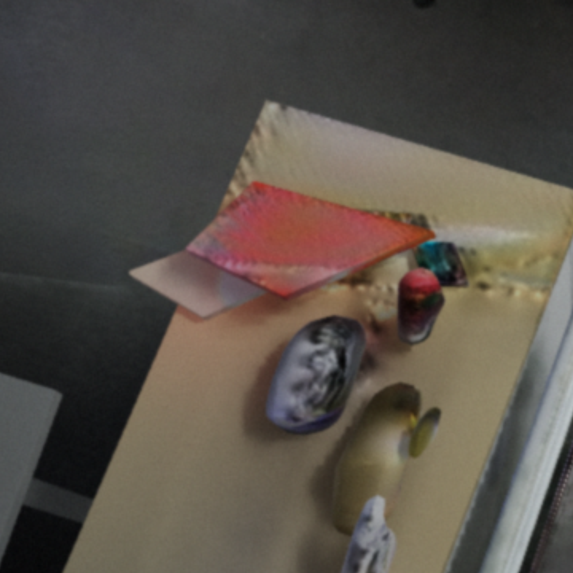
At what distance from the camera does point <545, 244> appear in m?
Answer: 1.36
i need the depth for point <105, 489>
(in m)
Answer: 1.39
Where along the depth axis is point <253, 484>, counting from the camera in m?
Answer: 1.36
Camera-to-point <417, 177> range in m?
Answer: 1.42
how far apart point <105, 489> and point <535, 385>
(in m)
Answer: 0.57
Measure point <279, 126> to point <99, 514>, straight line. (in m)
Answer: 0.51
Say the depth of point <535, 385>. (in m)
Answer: 1.58
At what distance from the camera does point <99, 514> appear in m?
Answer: 1.39
